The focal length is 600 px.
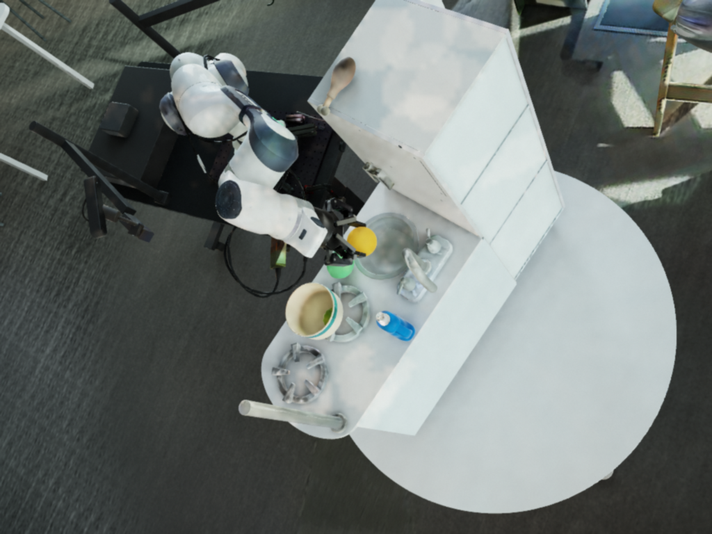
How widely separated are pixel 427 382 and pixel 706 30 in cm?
124.2

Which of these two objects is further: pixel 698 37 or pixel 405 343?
pixel 698 37

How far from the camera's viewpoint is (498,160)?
1.198 metres

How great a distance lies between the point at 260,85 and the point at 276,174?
1263 mm

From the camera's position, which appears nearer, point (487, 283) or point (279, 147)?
point (279, 147)

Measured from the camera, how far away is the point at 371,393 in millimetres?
1301

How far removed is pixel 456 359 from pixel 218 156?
1.207 meters

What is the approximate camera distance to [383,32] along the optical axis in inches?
43.00

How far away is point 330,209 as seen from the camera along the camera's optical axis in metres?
1.235

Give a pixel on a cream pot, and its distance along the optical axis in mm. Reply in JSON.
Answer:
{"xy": [306, 303], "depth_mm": 1404}

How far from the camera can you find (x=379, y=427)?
55.30 inches

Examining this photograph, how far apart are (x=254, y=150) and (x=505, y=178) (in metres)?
0.531

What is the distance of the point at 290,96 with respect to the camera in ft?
7.128

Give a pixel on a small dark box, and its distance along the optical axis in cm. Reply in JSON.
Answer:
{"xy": [125, 115], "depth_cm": 232.1}

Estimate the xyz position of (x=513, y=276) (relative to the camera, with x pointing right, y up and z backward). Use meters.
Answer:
(0.424, -0.025, -1.614)

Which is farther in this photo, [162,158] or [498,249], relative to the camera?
[162,158]

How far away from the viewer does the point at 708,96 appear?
2.169m

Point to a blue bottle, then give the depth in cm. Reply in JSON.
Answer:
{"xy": [405, 333], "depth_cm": 123.4}

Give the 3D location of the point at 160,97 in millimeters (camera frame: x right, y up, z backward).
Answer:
(-765, 662, -2341)

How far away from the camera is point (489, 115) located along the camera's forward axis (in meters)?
1.080
